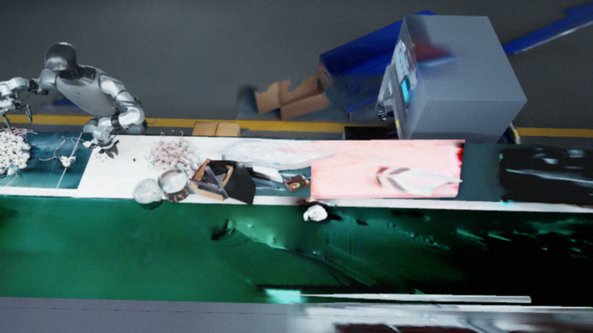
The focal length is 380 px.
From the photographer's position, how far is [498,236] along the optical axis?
170.9cm

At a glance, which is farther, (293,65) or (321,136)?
(293,65)

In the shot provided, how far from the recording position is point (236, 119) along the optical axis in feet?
9.99

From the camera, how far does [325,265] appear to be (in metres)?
1.62

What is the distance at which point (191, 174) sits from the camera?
1.84 m

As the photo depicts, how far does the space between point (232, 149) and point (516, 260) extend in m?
1.40

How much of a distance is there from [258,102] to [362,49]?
0.94 meters

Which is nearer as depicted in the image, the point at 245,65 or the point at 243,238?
the point at 243,238

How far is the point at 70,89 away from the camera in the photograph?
1729mm

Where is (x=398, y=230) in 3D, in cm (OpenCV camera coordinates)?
(46.5, 29.3, 171.6)

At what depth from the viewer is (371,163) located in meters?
1.89

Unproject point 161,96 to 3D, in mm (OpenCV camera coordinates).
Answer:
(-1132, -587, 3171)

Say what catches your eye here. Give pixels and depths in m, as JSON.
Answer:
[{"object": "pink rectangular slab", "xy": [440, 166], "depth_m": 1.880}, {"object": "metal can", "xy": [172, 183], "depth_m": 1.745}, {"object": "small white box", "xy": [274, 176], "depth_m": 1.826}, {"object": "clear plastic bag", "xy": [279, 153], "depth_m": 1.873}, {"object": "round shallow container", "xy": [142, 190], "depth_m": 1.807}, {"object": "open brown cardboard box", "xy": [196, 180], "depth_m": 1.687}]

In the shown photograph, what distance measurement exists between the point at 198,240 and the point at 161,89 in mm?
1976

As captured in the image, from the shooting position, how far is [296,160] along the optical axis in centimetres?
186.0

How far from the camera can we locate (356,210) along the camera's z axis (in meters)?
1.77

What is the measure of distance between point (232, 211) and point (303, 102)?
5.335 feet

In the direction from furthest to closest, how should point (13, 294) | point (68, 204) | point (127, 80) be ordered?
point (127, 80) > point (68, 204) > point (13, 294)
